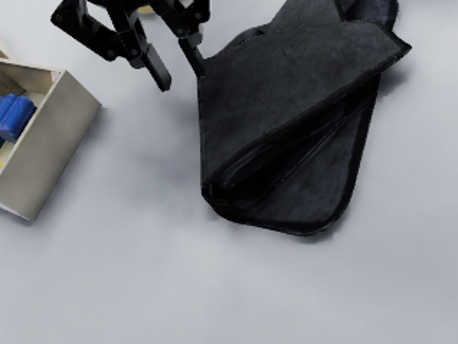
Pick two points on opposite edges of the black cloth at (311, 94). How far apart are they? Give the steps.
Physical span ≈ 14.6 cm
Opposite edges: (214, 55), (371, 118)
Span in the image = √((371 − 214)² + (118 − 55)²) = 169 px
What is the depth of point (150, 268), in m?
0.405
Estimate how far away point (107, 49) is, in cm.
41.0
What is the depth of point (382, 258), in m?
0.337
